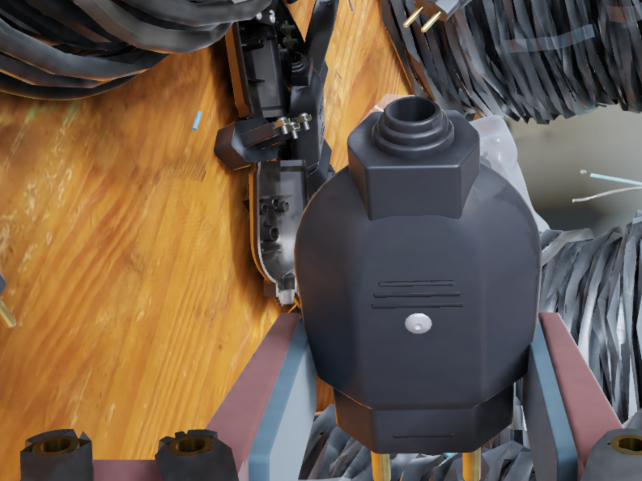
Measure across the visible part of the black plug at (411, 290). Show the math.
Real size: about 4.4 cm
Opposite edges: (298, 293), (540, 288)
Size in pixels = sqrt((540 - 298)^2 + (293 - 288)^2) = 242 px
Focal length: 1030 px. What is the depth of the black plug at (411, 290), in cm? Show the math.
Distance from the camera = focal length * real size / size in pixels = 1030 * 4.4 / 242 = 18.7 cm
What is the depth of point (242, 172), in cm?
55.4
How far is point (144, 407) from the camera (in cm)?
43.5
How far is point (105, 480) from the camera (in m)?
0.141
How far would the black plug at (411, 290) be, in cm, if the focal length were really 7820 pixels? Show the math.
Distance from the camera = focal length * real size / size in pixels = 7820 * 4.4 / 242 = 142.2 cm
